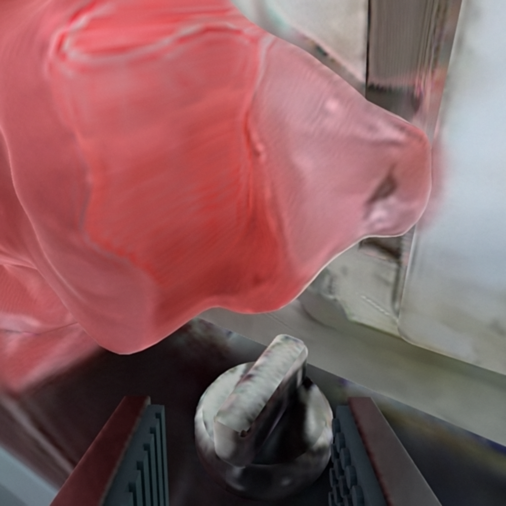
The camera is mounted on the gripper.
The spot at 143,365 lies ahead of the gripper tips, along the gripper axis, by 7.4 centimetres.
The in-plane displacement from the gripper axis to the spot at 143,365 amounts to 3.9 centimetres to the left and 1.8 centimetres down.
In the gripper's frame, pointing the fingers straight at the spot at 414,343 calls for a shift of 6.4 centimetres to the right and 1.4 centimetres down.
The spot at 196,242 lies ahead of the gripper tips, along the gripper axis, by 4.0 centimetres.
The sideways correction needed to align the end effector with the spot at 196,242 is 1.4 centimetres to the left.
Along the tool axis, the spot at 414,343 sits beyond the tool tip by 8.5 centimetres.
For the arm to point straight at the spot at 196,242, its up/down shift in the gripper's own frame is 3.4 centimetres up.
